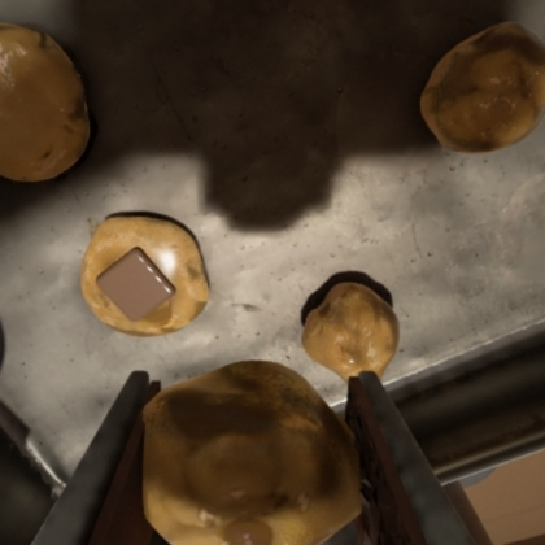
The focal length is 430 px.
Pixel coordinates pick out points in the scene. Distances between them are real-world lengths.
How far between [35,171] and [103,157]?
29 mm

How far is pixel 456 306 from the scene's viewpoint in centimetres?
22.1

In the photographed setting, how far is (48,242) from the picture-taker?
19.9 centimetres

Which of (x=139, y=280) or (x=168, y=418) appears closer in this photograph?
(x=168, y=418)

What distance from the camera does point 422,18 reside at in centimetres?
17.0

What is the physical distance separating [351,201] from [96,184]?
0.115m

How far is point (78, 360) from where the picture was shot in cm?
22.3

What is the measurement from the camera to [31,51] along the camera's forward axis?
16.1 centimetres

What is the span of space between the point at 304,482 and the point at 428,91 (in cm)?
15.1

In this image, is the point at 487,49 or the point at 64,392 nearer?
the point at 487,49

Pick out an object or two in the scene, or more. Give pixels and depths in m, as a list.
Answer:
- plain flat tan dough disc (39, 113): 0.169 m
- tan dough ball (345, 334): 0.189 m

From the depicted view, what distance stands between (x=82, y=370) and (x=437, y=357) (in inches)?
7.27

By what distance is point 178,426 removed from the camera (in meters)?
0.076

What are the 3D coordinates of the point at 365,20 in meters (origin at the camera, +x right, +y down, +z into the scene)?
(0.037, -0.102, 0.169)

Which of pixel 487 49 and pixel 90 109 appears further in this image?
pixel 90 109

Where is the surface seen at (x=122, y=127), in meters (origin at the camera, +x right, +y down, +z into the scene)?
(-0.065, -0.063, 0.181)

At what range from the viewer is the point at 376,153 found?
0.190 metres

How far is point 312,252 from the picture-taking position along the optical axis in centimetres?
20.6
